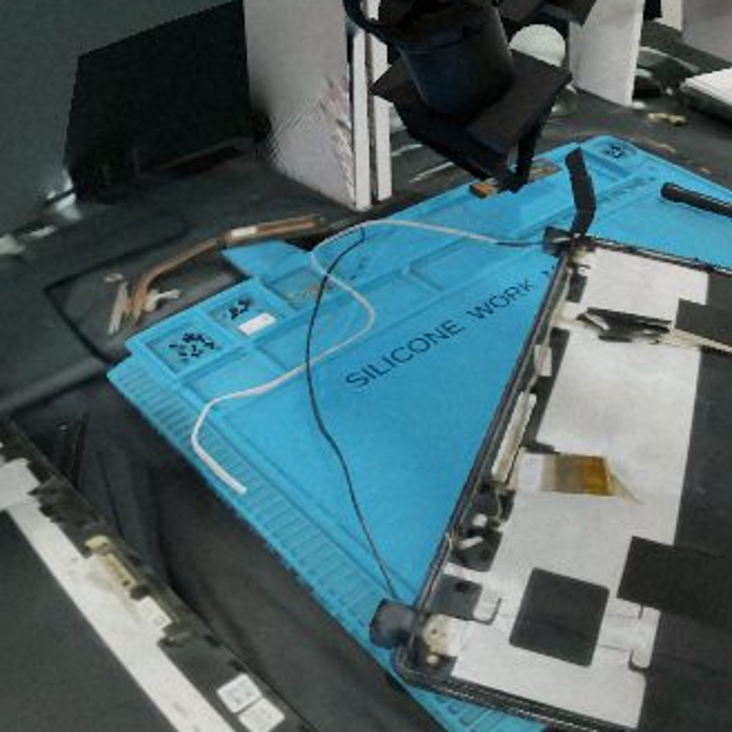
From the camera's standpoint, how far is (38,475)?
331 millimetres

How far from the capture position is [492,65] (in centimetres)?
43.5

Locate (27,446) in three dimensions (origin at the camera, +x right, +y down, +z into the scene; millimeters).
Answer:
(-149, 32, 350)

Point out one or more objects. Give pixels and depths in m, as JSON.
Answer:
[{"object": "disassembled laptop lid", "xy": [657, 421], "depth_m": 0.395}]

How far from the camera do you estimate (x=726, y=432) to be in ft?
1.273

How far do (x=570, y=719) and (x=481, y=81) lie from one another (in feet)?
1.067

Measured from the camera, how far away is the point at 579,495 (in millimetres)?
359

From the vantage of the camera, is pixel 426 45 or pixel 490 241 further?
pixel 490 241

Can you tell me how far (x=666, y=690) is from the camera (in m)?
0.282

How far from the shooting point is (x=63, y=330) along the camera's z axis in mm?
474

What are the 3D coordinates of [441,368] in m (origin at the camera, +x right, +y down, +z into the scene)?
(0.039, 0.001, 0.432)

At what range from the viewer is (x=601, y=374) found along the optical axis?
0.423 m

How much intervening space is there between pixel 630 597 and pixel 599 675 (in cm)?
4.0

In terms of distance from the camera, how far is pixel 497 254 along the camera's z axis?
517 millimetres

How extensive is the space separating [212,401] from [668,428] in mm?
221

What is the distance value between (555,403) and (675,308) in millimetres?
120
